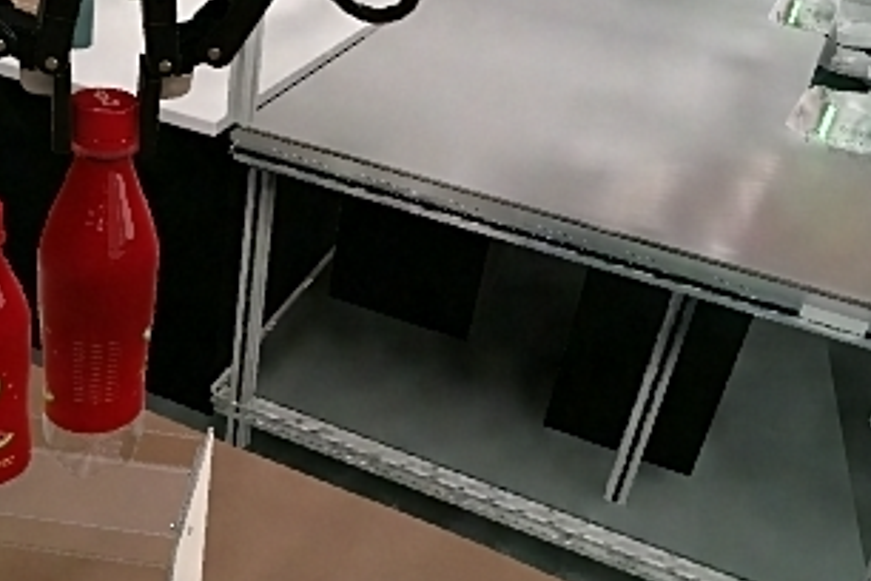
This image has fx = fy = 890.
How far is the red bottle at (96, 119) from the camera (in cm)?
34.0
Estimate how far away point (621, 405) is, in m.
1.751
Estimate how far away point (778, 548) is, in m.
1.619
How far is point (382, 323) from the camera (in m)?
2.093
